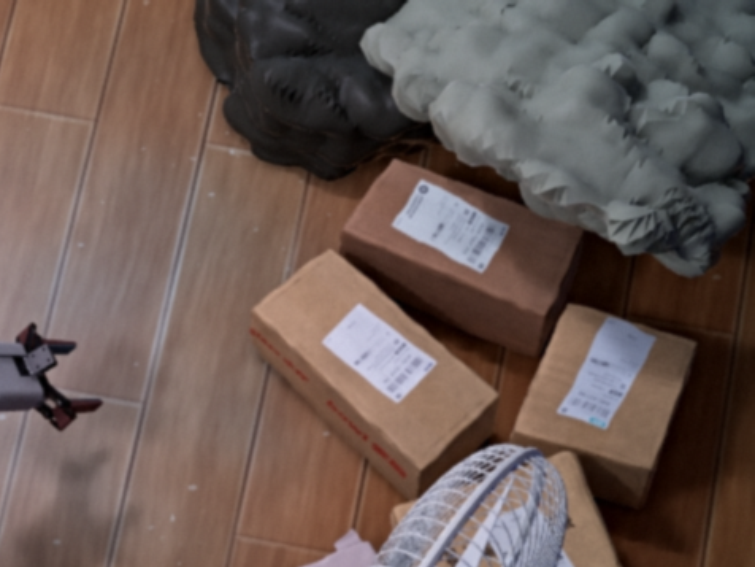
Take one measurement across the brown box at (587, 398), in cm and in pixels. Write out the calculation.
Real size: about 18.4 cm
Edges: (533, 379), (669, 427)
Size in the image = sqrt((669 - 533)^2 + (427 - 379)^2) = 144 px
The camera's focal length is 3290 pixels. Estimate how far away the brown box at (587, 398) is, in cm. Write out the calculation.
Distance = focal length * real size / size in the image = 3290 * 18.4 / 144 = 420.4 cm
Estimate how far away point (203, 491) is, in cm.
429.8
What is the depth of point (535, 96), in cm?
419.2
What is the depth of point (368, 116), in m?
4.365
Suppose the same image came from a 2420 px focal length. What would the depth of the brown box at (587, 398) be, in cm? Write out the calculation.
Distance = focal length * real size / size in the image = 2420 * 18.4 / 144 = 309.2 cm
